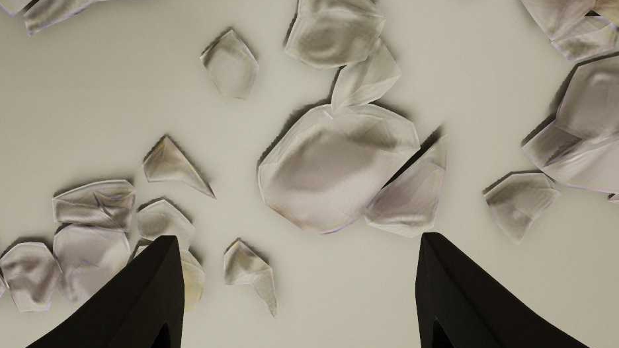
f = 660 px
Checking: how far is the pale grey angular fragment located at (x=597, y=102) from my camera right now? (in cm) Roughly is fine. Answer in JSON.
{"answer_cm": 21}
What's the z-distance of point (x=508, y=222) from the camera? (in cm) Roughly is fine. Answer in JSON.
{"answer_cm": 24}
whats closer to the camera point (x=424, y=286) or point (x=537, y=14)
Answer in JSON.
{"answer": "point (x=424, y=286)"}
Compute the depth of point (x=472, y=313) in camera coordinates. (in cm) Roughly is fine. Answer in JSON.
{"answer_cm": 8}
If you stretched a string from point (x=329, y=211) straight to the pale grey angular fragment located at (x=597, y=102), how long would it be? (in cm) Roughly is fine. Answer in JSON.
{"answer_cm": 9}
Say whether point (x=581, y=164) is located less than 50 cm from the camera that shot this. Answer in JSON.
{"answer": true}
